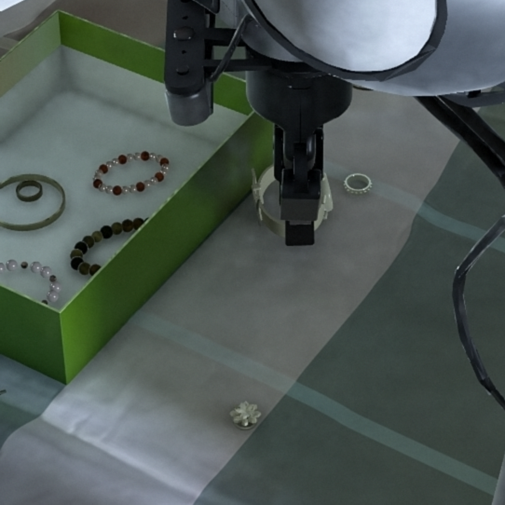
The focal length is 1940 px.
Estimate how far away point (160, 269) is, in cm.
141.9
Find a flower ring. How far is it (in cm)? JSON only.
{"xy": [248, 411], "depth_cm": 132.6}
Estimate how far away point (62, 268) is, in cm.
143.8
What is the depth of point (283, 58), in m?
1.297
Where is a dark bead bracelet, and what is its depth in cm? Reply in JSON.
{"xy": [81, 266], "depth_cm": 143.0}
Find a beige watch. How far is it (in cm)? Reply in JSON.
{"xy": [268, 174], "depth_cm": 149.6}
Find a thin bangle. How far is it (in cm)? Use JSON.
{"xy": [20, 226], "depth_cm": 146.5}
